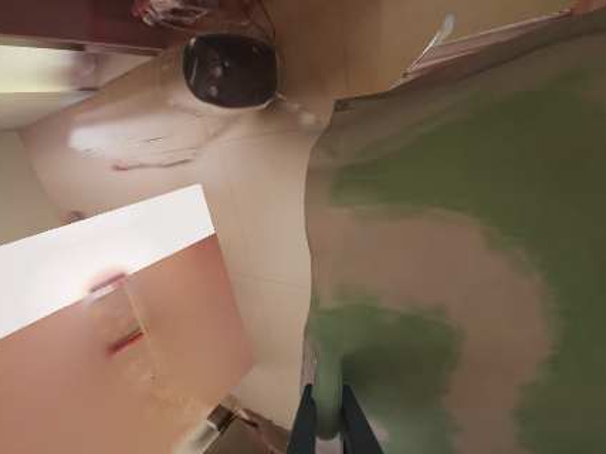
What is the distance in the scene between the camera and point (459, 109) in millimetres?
69

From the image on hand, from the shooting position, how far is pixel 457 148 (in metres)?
0.072

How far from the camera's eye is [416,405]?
10.9 centimetres

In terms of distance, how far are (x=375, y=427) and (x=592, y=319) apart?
0.298 ft

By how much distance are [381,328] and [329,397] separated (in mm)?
26

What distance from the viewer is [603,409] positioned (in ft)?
0.294

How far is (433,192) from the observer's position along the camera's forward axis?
7.8 cm

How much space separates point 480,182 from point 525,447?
4.35 inches

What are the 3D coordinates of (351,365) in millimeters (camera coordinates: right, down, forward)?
(17, 46, 98)

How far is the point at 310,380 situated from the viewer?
0.108m

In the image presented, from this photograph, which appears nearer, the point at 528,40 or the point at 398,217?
the point at 528,40

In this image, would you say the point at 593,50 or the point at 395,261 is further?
the point at 395,261

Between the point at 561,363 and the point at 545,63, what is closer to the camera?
the point at 545,63

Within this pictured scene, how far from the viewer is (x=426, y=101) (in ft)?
0.230

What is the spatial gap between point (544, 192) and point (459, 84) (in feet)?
0.109

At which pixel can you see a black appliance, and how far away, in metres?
[215, 68], 0.991 metres

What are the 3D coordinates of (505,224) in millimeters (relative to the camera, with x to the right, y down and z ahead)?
(53, -1, 76)

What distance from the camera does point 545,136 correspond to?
0.213 ft
